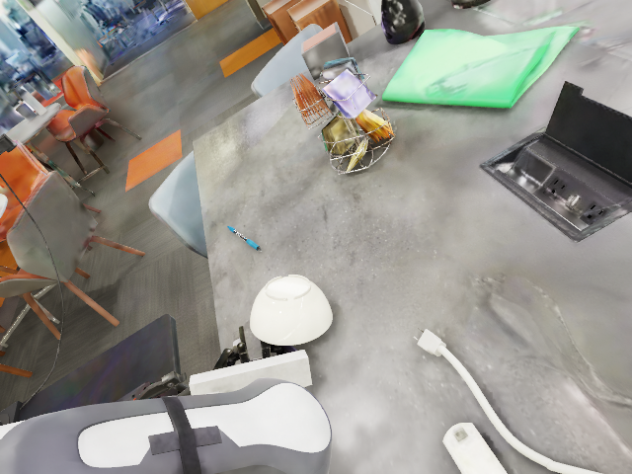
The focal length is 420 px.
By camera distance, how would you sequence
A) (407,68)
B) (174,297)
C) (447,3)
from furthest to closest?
(174,297) → (447,3) → (407,68)

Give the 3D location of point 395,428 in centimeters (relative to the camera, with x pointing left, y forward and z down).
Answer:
(-10.0, 52.4, 24.0)

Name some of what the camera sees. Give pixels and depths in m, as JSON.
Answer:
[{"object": "green folded cloth", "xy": [496, 73], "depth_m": 0.845}, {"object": "white power strip", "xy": [485, 461], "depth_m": 0.438}, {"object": "black jug", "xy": [408, 14], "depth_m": 1.103}, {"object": "white bowl", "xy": [284, 303], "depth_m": 0.608}]

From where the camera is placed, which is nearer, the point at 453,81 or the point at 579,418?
the point at 579,418

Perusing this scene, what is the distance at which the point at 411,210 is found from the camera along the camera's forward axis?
74.9cm

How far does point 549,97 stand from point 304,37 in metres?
1.259

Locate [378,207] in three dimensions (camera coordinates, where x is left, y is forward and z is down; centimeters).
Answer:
(-11.9, 79.1, -5.5)

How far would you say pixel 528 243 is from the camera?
606 millimetres

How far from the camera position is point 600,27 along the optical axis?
2.761 feet

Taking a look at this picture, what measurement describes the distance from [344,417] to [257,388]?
0.829 feet

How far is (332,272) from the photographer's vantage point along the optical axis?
2.423ft

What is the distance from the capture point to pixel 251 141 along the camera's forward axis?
1.192m

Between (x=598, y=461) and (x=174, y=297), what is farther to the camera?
(x=174, y=297)

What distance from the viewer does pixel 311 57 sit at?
121.9 cm

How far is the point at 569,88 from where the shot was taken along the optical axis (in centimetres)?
66.5

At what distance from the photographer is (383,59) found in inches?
45.56

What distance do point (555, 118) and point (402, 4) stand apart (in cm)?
59.5

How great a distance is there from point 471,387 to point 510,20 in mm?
916
